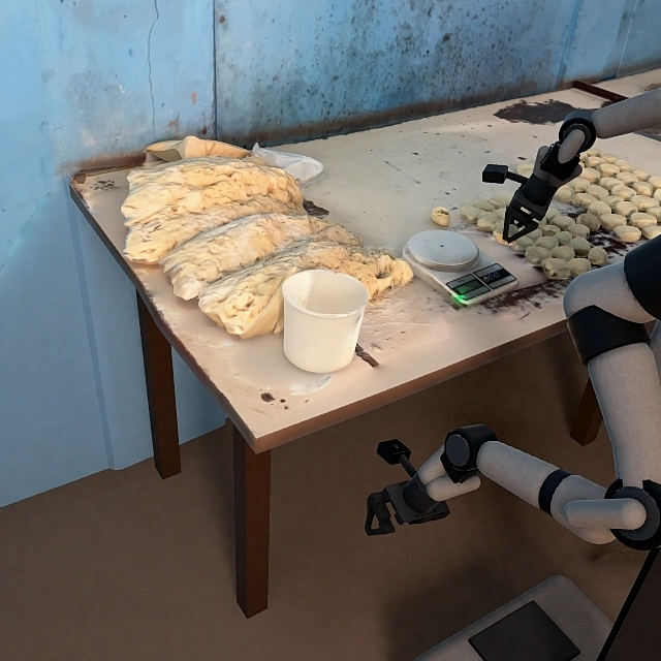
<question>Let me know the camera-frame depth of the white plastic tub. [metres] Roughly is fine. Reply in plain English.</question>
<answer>It's about 1.2 meters away.</answer>
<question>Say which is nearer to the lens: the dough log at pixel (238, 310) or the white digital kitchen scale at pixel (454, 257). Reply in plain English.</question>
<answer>That would be the dough log.</answer>
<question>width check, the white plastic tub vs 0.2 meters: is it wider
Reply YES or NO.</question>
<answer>NO</answer>
